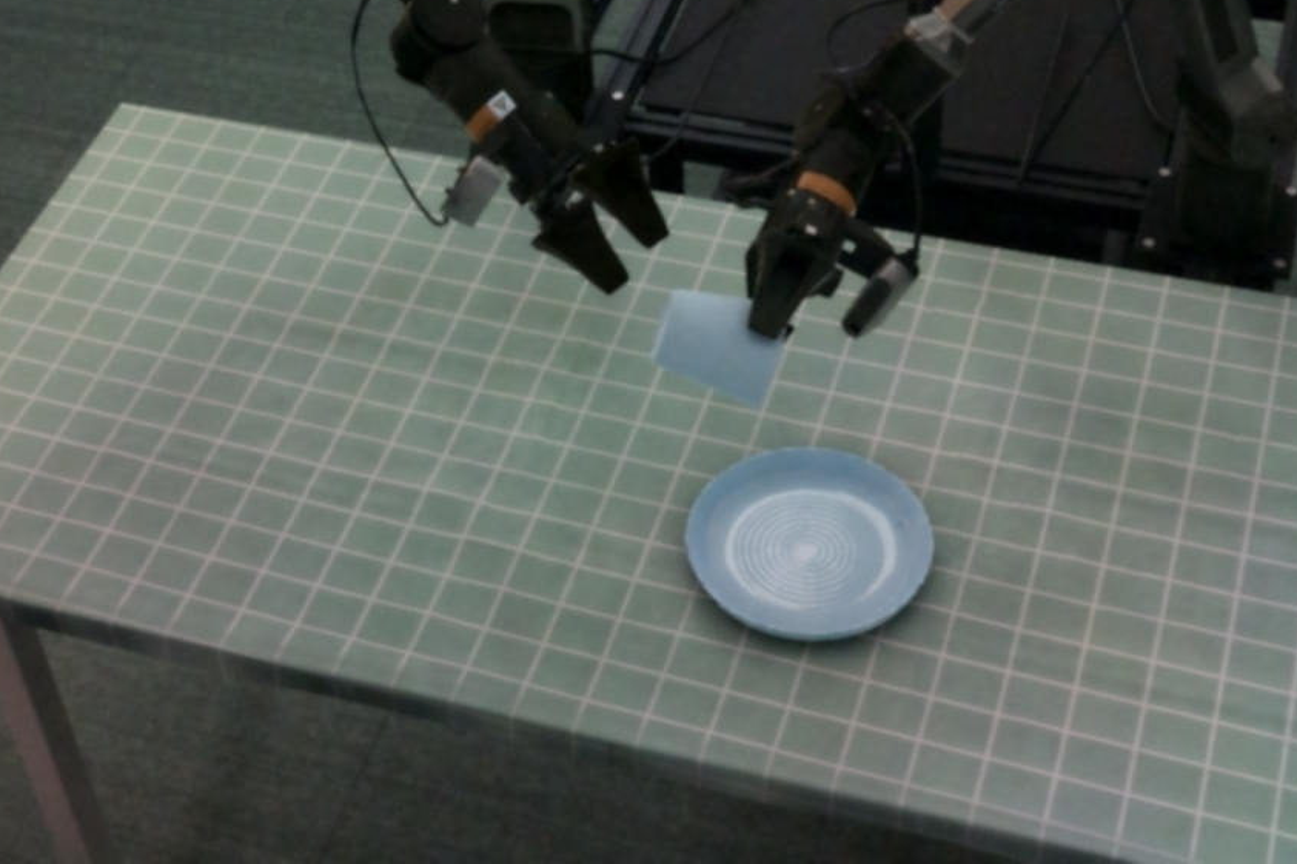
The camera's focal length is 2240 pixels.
Operator: Edge to edge, how wide is the blue plate at x=823, y=553? (Unit: m) Return JSON.
Robot: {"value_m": 0.2}
Operator: How far apart are the blue cup at x=712, y=348 and the blue plate at x=823, y=553 in real space, point to point? (Unit: m) Return JSON.
Robot: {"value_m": 0.2}
Operator: Can you tell whether the blue cup is broader than 0.028 meters? Return JSON.
Robot: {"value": true}
